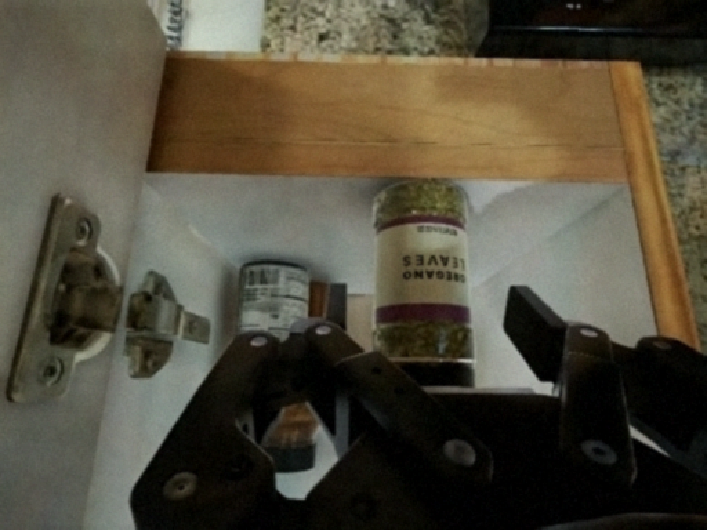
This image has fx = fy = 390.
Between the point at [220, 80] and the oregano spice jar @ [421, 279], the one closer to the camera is the oregano spice jar @ [421, 279].
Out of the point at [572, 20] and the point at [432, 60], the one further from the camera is the point at [572, 20].
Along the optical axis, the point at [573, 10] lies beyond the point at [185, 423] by 37.9 centimeters.
